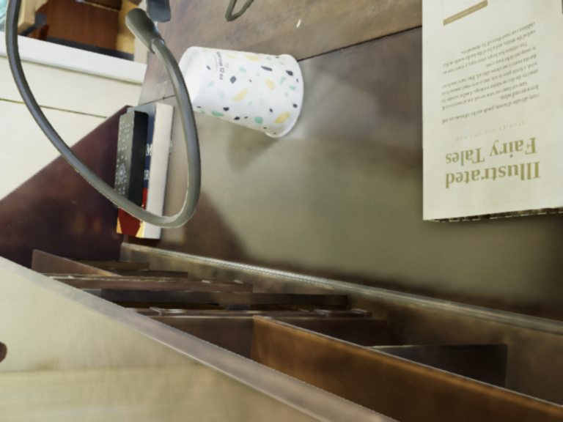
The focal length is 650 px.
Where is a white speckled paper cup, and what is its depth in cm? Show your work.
Position in the image: (277, 100)
Opposite edges: (237, 123), (243, 52)
Size in pixels = √((243 − 237)² + (123 − 52)²) = 71 px
Physical size ≈ 7.2 cm
Distance = focal length × physical size / size in pixels = 650 × 7.2 / 71 = 65.9 cm
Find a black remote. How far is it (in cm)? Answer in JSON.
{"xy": [133, 149], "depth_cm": 90.2}
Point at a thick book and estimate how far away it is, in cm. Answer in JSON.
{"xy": [152, 171], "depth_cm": 90.7}
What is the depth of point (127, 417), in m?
0.327
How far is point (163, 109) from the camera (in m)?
0.912
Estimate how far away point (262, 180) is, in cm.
71.7
